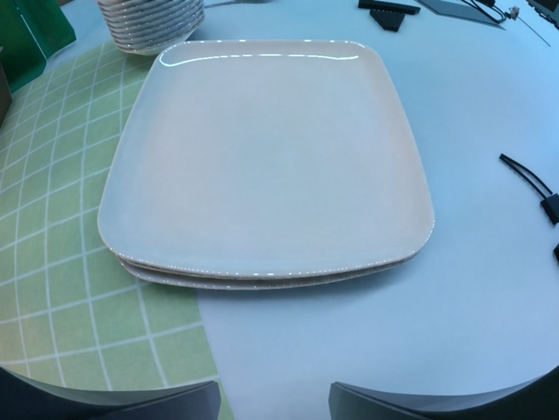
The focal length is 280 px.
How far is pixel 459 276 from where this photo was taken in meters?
0.193

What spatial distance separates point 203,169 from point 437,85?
12.19 inches

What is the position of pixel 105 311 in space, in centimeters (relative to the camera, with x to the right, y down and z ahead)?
(-13.4, 7.9, 17.5)

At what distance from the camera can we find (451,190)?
0.748 feet

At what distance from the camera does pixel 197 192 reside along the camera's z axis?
19.1 cm

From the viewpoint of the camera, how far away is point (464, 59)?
0.337 m

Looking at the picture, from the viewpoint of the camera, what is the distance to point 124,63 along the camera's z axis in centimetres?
30.2

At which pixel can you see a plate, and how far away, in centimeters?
[313,189], 19.3 centimeters

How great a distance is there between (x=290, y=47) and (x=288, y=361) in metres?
0.285

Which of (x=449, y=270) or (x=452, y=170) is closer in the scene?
(x=449, y=270)

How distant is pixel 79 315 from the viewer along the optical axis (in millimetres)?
171

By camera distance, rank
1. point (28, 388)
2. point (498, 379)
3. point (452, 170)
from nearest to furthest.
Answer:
point (28, 388), point (498, 379), point (452, 170)

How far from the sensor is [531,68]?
374mm

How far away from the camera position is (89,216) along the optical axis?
0.208m

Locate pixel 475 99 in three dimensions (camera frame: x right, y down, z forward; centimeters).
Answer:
(26.8, -15.0, 29.1)

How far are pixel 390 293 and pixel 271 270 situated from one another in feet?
0.316

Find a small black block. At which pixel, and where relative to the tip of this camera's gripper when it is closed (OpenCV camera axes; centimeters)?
[385,20], offset (17.1, -36.8, 26.0)

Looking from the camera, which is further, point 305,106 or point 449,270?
point 305,106

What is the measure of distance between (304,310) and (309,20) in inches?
15.39
